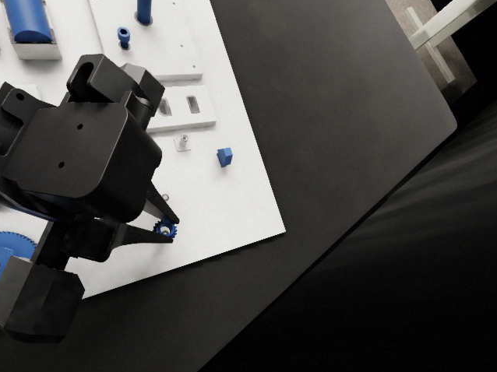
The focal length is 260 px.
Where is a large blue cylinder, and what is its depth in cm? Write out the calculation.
Pixel: (32, 20)
Edge pixels: (10, 24), (45, 14)
Span in the image = sqrt((45 - 10)^2 + (24 - 14)^2) = 36 px
Actual span: about 3.4 cm
Distance = focal length * actual span / span in the image = 260 * 3.4 / 36 = 24.6 cm
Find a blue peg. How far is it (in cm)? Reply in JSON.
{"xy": [145, 5], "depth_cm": 29.3}
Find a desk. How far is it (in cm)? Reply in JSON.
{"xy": [448, 16], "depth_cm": 110.7}
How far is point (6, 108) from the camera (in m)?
0.120
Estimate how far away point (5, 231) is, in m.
0.238
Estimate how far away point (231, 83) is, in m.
0.355
